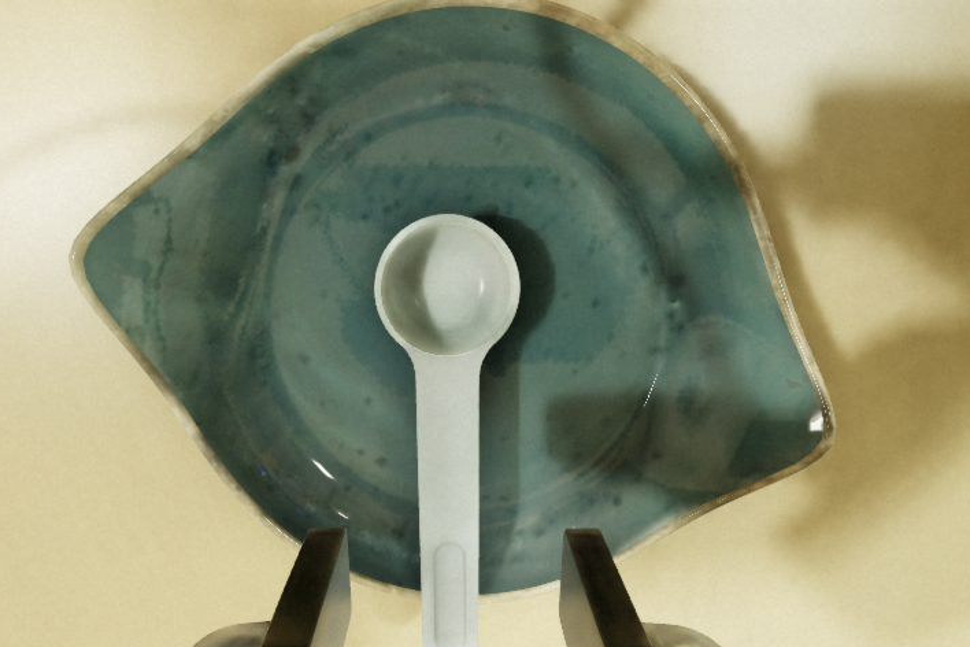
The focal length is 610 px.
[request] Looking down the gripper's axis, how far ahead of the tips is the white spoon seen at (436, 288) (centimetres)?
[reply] 8.9cm
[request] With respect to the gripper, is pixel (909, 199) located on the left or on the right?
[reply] right
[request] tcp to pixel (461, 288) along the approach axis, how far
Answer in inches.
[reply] 3.5in
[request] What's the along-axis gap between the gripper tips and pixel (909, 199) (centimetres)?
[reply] 10.4cm
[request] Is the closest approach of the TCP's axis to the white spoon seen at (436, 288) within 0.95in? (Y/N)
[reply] N
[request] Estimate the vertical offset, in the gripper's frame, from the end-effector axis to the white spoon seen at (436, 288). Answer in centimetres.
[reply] 4.6cm up
